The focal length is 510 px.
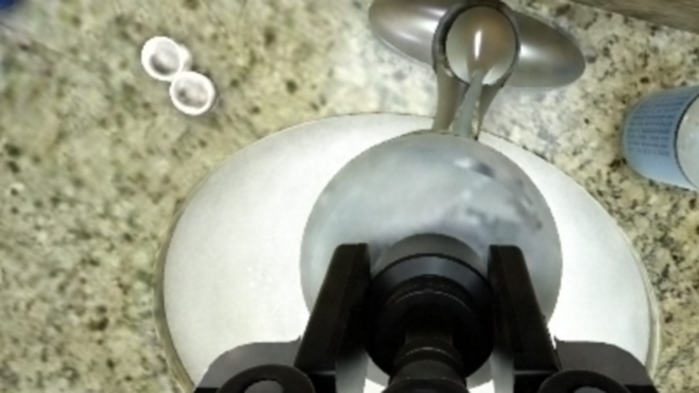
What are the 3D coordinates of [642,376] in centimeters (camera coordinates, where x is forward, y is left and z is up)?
(6.2, -3.9, -2.4)

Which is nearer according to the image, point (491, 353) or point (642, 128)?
point (491, 353)

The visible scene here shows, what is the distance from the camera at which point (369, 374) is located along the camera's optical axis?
0.389ft

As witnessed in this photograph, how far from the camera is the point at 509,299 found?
78mm

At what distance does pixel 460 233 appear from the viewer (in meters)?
0.10

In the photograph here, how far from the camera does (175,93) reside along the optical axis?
41.7 centimetres

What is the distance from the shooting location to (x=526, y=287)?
0.264ft

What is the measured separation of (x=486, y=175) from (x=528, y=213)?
1.3 centimetres

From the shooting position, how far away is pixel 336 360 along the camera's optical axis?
0.07m

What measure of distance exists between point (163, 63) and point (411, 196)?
0.36m

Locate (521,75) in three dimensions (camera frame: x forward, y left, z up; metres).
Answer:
(0.364, -0.127, 0.087)

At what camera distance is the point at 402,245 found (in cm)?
10.1

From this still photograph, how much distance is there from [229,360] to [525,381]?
0.136 feet

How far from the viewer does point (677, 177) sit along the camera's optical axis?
286mm
